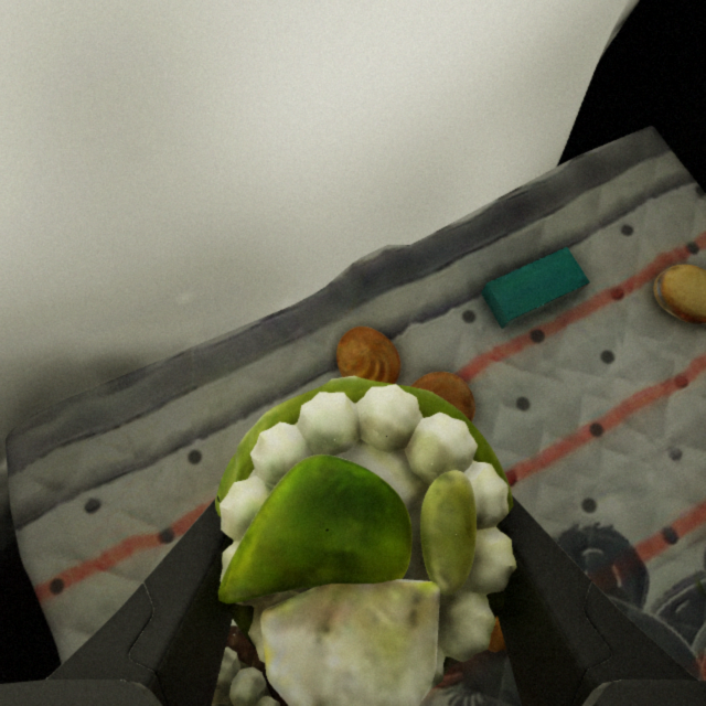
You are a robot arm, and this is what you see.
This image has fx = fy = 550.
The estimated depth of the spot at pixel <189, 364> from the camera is 34.6 cm.
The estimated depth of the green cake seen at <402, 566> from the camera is 9.7 cm.
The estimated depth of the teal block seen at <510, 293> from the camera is 34.4 cm.
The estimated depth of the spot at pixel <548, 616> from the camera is 9.5 cm.
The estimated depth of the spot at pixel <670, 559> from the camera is 31.6 cm.
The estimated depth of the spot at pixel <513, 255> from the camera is 36.8 cm.
